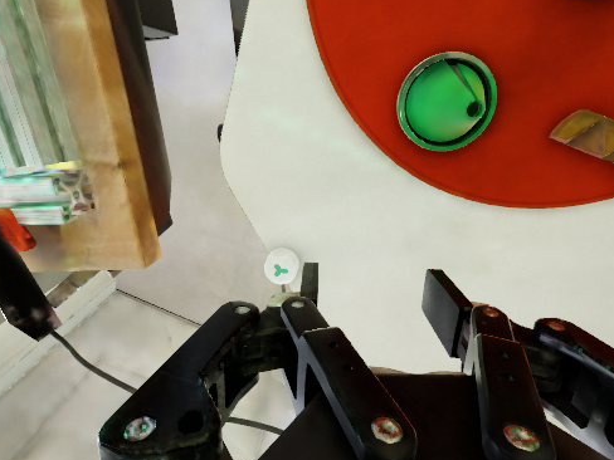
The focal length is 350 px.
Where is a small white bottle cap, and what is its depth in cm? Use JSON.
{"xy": [281, 272], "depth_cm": 31.8}
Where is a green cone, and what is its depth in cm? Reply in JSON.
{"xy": [451, 96], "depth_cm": 21.5}
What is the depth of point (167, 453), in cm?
6.6
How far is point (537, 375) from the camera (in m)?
0.115
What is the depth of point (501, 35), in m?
0.246
